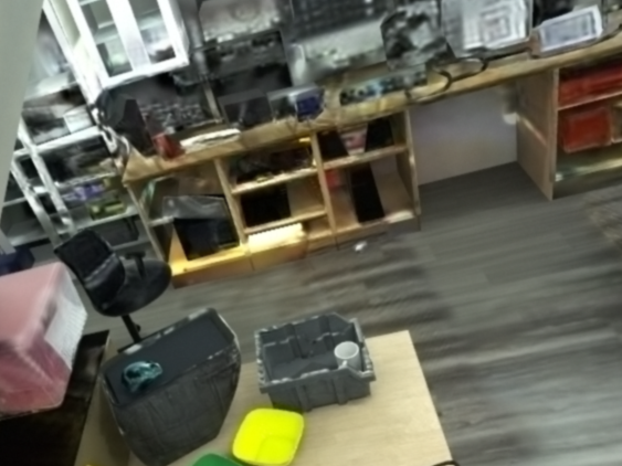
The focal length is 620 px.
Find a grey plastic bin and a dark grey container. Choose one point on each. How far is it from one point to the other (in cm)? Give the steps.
Grey plastic bin: pixel (304, 351), depth ≈ 216.8 cm
Dark grey container: pixel (154, 420), depth ≈ 188.5 cm
Offset across the image ≈ 52.4 cm
Depth offset = 216.8 − 188.5 = 28.3 cm
Total distance = √(offset across the image² + depth offset²) = √(52.4² + 28.3²) = 59.6 cm
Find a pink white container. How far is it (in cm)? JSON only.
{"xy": [3, 357], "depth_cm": 178.2}
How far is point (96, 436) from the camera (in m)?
1.880
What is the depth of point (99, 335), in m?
2.112
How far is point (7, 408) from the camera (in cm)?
187.9
